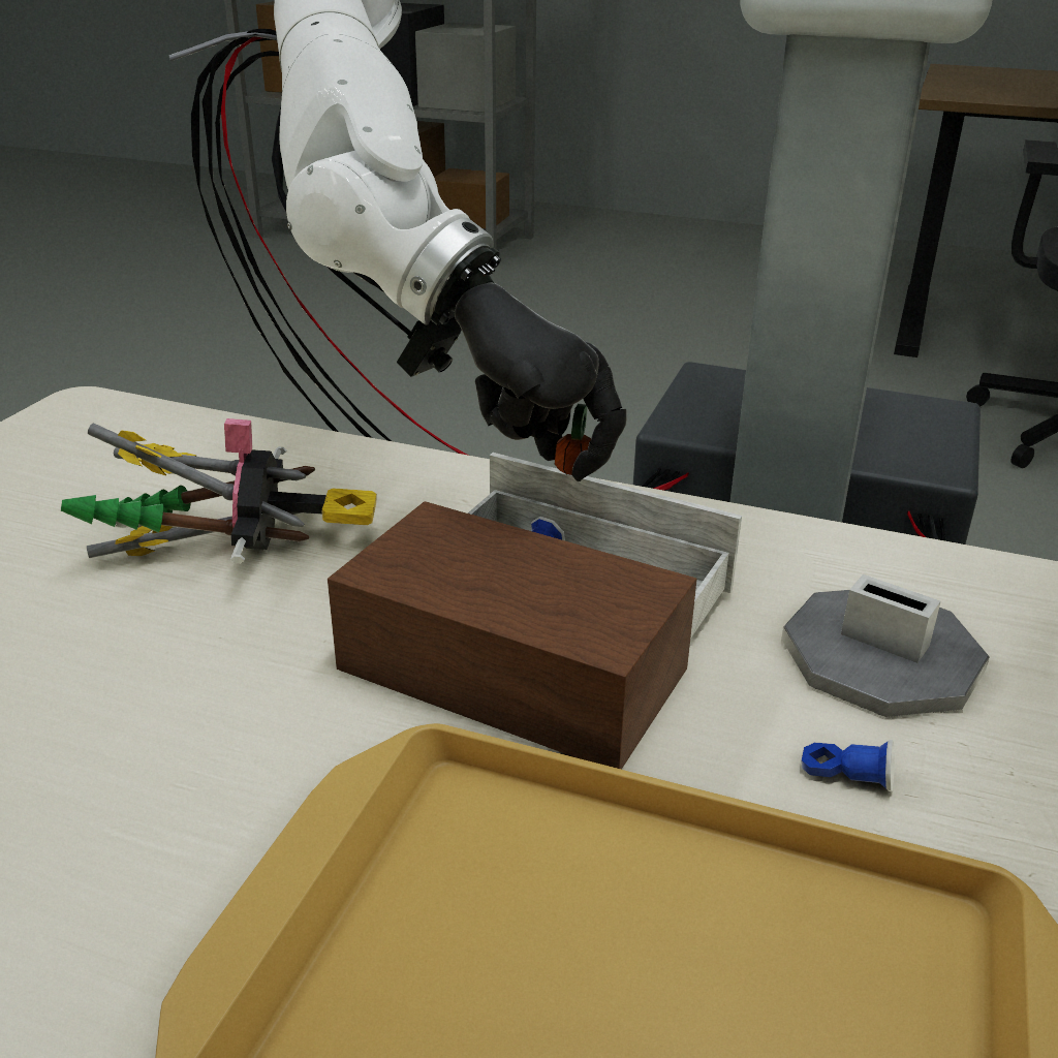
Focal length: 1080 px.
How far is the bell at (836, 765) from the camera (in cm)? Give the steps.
Actual size ~ 5.7 cm
Edges: (801, 765), (893, 765)
Size in the image = 893 - 801 = 92 px
Depth = focal length * actual size / size in the image = 1080 * 5.7 / 92 = 66.9 cm
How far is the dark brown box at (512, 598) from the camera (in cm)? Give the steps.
Actual size ~ 24.4 cm
Edges: (352, 558), (690, 644)
Size in the image = sqrt((690 - 352)**2 + (644 - 558)**2) = 349 px
Depth = focal length * actual size / size in the image = 1080 * 24.4 / 349 = 75.5 cm
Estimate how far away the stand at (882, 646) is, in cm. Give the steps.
Actual size ~ 13.7 cm
Edges: (796, 611), (976, 685)
Size in the image = sqrt((976 - 796)**2 + (685 - 611)**2) = 195 px
Depth = focal length * actual size / size in the image = 1080 * 13.7 / 195 = 75.9 cm
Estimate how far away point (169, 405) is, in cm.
117.1
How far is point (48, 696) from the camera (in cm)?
75.6
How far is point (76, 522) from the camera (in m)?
0.960
